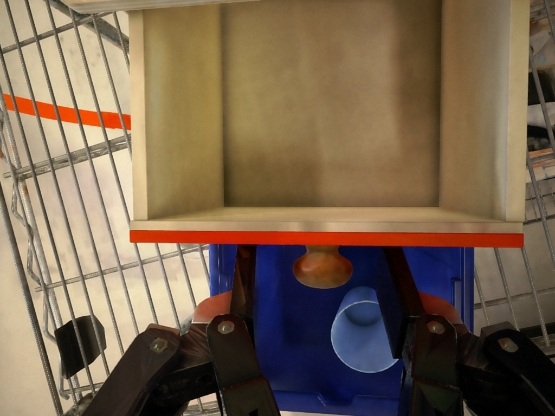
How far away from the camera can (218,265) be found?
0.766ft

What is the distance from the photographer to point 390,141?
20.2 cm

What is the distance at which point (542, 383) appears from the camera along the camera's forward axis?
4.23 inches

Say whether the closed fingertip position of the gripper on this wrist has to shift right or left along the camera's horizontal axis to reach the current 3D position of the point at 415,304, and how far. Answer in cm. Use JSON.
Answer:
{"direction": "right", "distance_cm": 2.8}

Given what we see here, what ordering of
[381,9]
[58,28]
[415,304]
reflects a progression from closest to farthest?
[415,304] → [381,9] → [58,28]

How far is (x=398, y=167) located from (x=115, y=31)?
2.106 feet

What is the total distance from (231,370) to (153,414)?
3.3 cm

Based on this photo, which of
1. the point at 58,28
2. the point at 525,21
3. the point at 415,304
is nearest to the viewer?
the point at 525,21

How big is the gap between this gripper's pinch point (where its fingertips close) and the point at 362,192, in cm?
5.2

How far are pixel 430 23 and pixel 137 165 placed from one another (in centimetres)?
15.1

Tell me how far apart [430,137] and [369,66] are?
4.4 centimetres

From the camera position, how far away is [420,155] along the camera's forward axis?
20.0 cm

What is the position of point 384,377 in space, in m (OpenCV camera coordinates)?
(0.078, 0.124, 0.309)

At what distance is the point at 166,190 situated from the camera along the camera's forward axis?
147mm

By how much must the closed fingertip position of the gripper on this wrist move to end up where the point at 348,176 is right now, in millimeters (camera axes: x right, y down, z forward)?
(19, -36, 36)

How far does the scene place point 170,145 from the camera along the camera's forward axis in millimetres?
150

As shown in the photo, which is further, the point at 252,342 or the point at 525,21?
the point at 252,342

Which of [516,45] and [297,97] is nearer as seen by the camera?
[516,45]

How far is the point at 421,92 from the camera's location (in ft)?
0.651

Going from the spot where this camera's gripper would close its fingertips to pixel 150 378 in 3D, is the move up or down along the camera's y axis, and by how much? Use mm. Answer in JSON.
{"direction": "down", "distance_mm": 24}

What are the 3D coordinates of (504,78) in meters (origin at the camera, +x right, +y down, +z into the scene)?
(0.063, -0.036, 0.118)

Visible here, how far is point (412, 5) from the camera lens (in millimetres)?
197

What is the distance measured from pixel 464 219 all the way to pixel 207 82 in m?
0.123

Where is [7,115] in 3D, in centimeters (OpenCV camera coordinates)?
(-27.5, -9.5, 43.0)

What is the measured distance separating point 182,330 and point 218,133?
0.511 m

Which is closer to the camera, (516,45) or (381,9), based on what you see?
(516,45)

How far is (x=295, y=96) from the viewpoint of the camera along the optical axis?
208mm
